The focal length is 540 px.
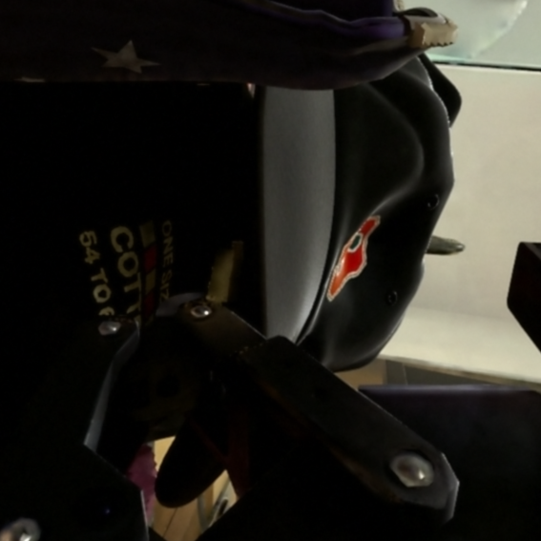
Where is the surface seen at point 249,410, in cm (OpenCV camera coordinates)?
(-0.4, 2.4, 9.5)

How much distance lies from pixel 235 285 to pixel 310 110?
0.057m

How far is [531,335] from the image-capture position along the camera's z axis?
0.148 meters

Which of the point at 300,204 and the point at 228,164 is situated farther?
the point at 228,164

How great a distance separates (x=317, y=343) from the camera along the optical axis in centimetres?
22.0

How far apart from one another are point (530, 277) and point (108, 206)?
12.5cm

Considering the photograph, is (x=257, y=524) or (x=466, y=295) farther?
(x=466, y=295)

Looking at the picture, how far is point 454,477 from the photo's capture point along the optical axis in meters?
0.071

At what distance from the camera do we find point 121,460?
0.354 ft

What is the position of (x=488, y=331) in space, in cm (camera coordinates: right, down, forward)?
(66.7, 18.6, 169.9)

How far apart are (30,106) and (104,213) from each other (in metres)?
0.039

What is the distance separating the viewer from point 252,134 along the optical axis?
113mm

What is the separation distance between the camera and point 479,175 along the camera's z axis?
67.44 inches

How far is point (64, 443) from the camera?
0.081m

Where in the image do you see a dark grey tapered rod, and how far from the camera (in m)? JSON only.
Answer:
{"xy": [438, 246], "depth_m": 0.517}

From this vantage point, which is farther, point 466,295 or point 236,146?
point 466,295

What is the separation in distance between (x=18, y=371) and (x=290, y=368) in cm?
10.7

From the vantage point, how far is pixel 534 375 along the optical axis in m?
1.425
